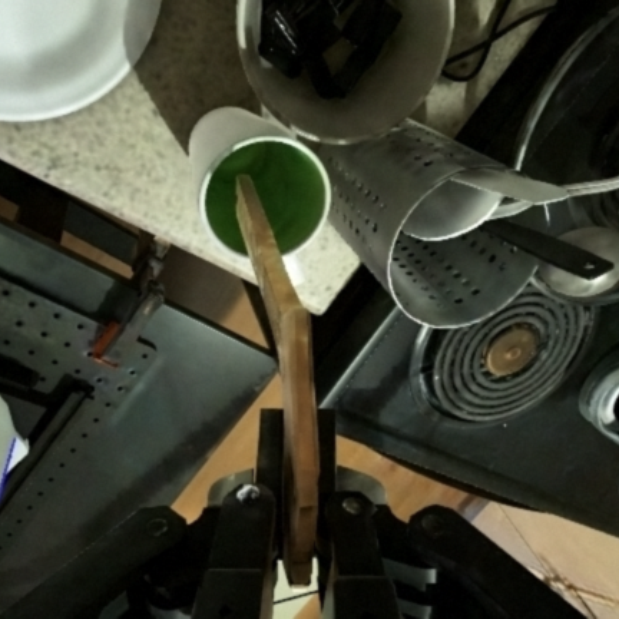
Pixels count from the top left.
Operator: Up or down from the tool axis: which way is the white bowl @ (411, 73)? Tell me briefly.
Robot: The gripper should go up.
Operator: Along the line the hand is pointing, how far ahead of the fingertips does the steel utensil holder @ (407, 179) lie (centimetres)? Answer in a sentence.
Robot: Counting only the direction the gripper points, the steel utensil holder @ (407, 179) is ahead of the jaw tips by 23.0 centimetres.
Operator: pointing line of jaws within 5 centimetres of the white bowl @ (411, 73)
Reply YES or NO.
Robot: NO.
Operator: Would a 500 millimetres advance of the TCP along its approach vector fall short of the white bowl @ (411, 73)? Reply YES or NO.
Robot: NO.
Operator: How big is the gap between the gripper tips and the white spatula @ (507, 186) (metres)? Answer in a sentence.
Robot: The gap between the jaw tips and the white spatula @ (507, 186) is about 0.227 metres.
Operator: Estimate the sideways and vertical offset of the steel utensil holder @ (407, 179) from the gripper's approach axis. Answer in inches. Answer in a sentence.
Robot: It's 2.8 inches right and 1.3 inches up in the gripper's frame.
